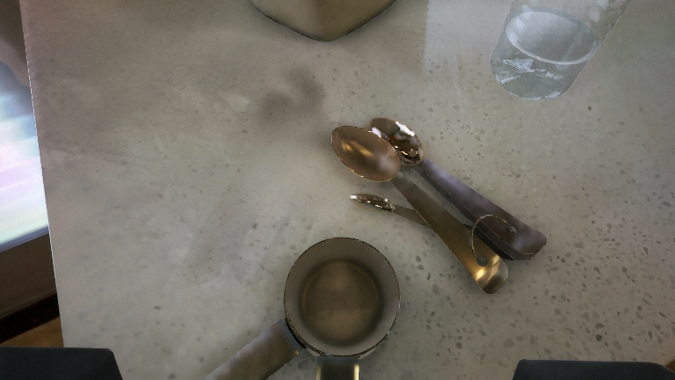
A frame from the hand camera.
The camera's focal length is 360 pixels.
In this picture, how far from the camera is the measuring spoons at (382,143)? A rough figure will do.

roughly 24cm

Which sits closer to the camera, point (202,57) or the small metal measuring cup at (344,286), in this frame?

the small metal measuring cup at (344,286)

is point (105,298) more distant from the lens than point (490,137)

no

Camera-to-point (645,86) range? A rough figure will do.

roughly 29cm

Please determine how far apart the measuring spoons at (382,143) and point (233,157) are. A rough figure will do.

roughly 10cm

For my depth test, please say which of point (130,200) and point (424,8) is the farther object.

point (424,8)

is the camera less than 14cm away from point (233,157)

no

Length of the straight line joining point (490,137) and the small metal measuring cup at (344,286)? A rough figure will do.

roughly 15cm

